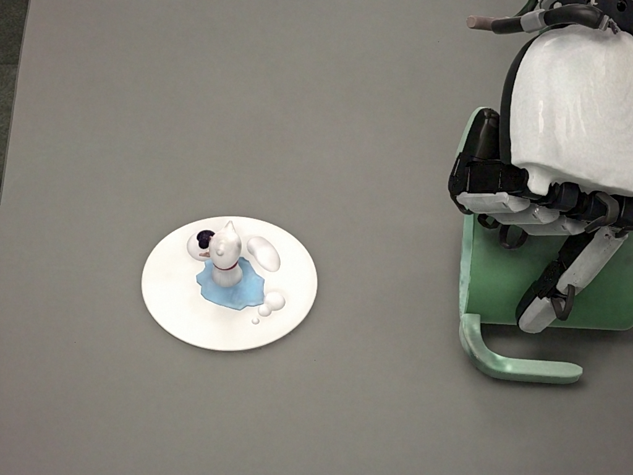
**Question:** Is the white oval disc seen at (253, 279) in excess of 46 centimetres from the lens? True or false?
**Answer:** true

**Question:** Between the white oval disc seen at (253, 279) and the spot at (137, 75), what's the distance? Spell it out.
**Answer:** twenty-one centimetres

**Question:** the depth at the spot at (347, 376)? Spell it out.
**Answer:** one hundred eight centimetres

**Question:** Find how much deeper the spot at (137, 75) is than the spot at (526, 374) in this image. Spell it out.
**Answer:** nineteen centimetres

